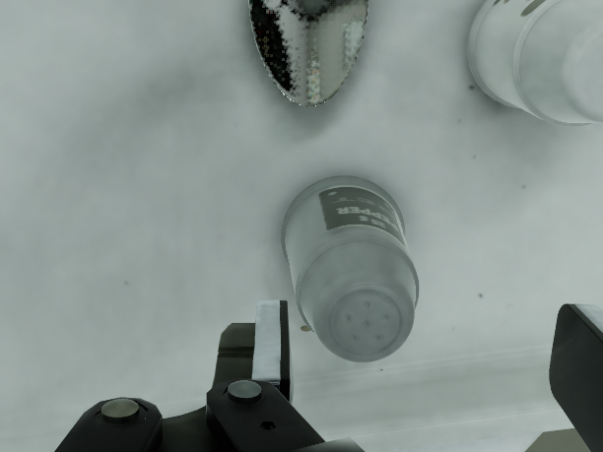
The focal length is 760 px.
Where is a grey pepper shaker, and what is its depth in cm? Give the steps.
Pixel: (366, 267)
Opposite edges: (292, 284), (410, 254)
Size in pixels = √((410 - 292)² + (284 - 254)²) = 122 px
Real size ≈ 3.6 cm
Depth = focal length × real size / size in pixels = 760 × 3.6 / 122 = 22.4 cm
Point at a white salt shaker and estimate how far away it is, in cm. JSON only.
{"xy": [543, 44], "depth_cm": 20.1}
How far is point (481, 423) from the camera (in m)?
0.276
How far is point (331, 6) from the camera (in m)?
0.245
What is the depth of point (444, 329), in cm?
29.1
